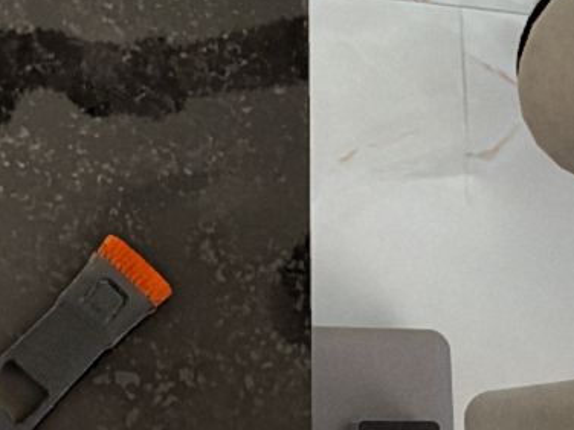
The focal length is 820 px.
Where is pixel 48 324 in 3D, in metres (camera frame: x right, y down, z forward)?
(-0.142, 0.065, 0.477)

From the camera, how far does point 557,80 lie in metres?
0.288

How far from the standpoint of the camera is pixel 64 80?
1.789 ft

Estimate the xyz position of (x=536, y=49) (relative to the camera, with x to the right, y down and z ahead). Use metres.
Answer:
(0.089, -0.059, 0.300)

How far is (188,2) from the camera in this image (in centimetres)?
57.9

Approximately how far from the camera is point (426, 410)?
4.355 ft

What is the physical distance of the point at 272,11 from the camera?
23.22 inches

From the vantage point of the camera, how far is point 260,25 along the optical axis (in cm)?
58.5

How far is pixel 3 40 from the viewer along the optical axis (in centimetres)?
54.4

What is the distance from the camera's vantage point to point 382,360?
52.56 inches

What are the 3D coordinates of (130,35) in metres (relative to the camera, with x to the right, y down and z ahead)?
(-0.108, -0.122, 0.563)

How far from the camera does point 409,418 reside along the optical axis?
1.319m
